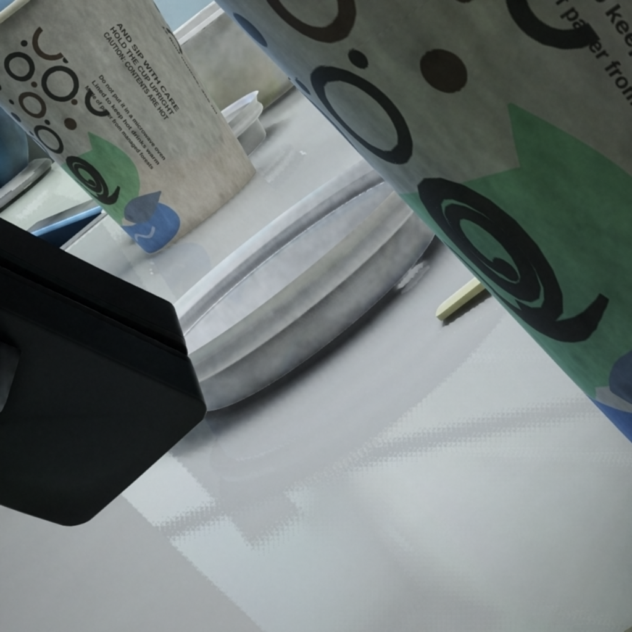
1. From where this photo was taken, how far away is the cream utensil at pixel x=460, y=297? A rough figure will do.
37 centimeters.
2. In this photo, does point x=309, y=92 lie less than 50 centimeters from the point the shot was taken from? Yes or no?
Yes.
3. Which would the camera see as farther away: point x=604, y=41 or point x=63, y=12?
Point x=63, y=12.
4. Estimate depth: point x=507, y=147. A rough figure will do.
20 centimeters.
